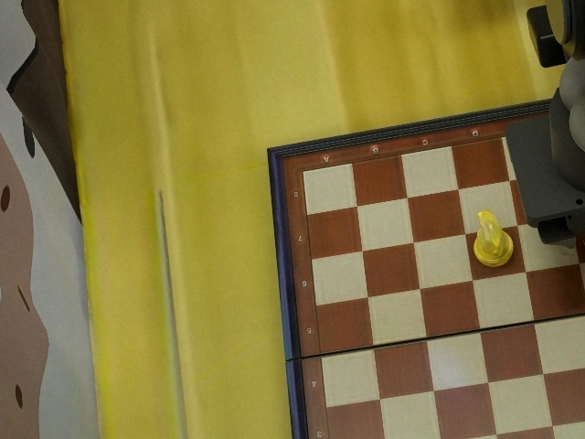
> What depth would a depth sensor at the camera report for point [164, 221]?
1.041 m
> please estimate depth for point [583, 152]
0.772 m
> depth of point [224, 89]
1.083 m
> how far away is point [345, 31] from the camera in this shot
1.085 m
> depth of point [236, 86]
1.082 m
